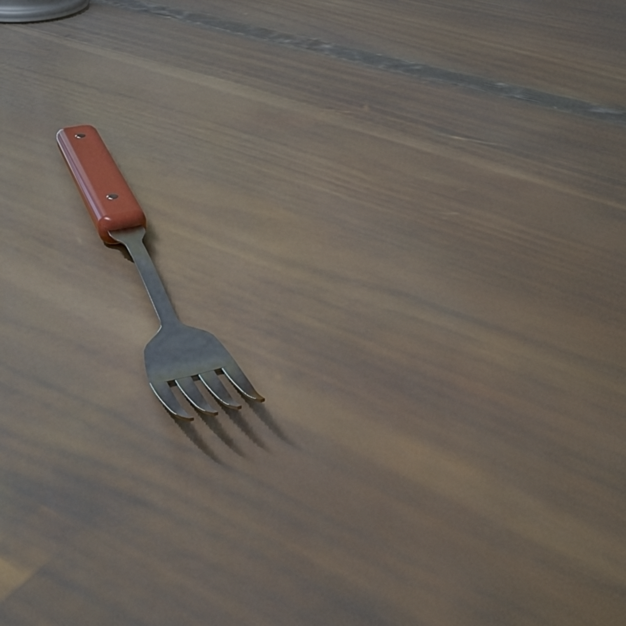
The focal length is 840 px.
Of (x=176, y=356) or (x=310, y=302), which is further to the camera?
(x=310, y=302)

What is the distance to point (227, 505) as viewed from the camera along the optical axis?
0.20m

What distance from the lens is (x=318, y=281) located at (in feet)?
0.92

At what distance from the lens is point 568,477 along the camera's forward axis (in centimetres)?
21.1

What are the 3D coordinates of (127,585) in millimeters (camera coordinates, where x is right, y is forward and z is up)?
(-40, 182, -58)

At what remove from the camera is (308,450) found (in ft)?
0.71

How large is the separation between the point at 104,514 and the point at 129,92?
270 mm

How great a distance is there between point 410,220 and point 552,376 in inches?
3.78

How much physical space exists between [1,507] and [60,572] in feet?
0.08

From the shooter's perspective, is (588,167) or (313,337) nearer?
(313,337)

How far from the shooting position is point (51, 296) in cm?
26.9

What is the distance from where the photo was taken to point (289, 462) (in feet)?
0.70

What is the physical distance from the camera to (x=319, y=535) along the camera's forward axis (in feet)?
0.64

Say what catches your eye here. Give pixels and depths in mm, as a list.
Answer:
- fork [105, 184]: 310 mm

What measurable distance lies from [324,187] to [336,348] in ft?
0.34

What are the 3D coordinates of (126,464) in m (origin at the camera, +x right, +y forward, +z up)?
(-0.046, 0.211, -0.038)

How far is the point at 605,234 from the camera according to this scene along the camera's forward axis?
1.025 ft

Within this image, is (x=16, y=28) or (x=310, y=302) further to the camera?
(x=16, y=28)
